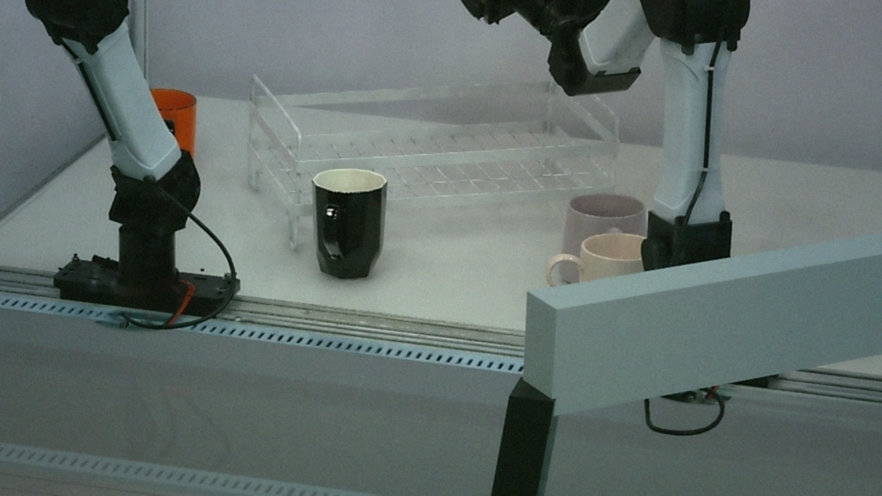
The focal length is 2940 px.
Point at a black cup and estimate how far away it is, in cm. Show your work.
Pixel: (360, 207)
Edges: (349, 168), (349, 280)
Apparent size = 280 − 168 = 112 px
Physical size ≈ 13.2 cm
Depth = focal length × physical size ÷ apparent size = 2940 × 13.2 ÷ 112 = 346.5 cm
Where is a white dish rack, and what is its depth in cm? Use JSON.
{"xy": [505, 88], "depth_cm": 372.4}
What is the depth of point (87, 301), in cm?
325.8
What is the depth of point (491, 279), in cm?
337.4
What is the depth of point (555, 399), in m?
2.283
